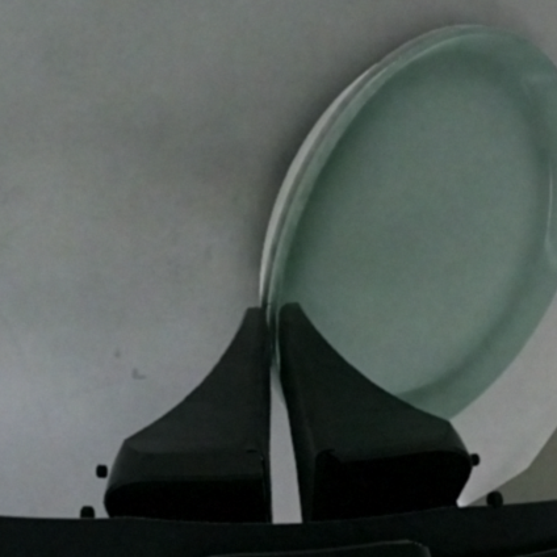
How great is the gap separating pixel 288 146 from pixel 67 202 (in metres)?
0.068

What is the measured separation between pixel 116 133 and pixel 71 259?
3.8 cm

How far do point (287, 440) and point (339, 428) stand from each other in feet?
0.474

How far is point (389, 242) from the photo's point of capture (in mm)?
147

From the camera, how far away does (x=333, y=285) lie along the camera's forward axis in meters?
0.145

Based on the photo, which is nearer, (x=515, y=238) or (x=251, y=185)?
(x=251, y=185)

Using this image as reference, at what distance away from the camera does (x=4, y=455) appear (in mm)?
123

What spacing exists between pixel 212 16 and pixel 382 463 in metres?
0.110

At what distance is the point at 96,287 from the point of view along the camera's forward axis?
0.377 ft

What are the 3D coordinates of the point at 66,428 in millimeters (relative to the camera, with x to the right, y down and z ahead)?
(-77, 55, 131)

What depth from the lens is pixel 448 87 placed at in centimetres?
13.0

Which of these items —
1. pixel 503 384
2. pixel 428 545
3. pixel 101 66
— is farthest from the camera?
pixel 503 384

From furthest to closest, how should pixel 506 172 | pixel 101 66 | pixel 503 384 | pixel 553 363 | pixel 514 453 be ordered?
1. pixel 514 453
2. pixel 553 363
3. pixel 503 384
4. pixel 506 172
5. pixel 101 66

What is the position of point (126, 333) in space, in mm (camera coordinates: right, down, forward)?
(-49, 18, 126)

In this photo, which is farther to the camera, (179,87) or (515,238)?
(515,238)

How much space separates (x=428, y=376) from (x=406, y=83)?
0.146 meters

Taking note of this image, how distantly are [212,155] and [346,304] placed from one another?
73 mm

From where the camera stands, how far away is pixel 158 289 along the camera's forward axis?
0.125 m

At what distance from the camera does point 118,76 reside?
93 millimetres

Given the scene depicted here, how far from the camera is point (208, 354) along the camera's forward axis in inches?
5.69

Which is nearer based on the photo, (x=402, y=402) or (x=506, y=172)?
(x=402, y=402)

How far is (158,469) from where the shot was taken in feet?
0.153

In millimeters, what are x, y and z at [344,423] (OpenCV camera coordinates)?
(10, 21, 58)
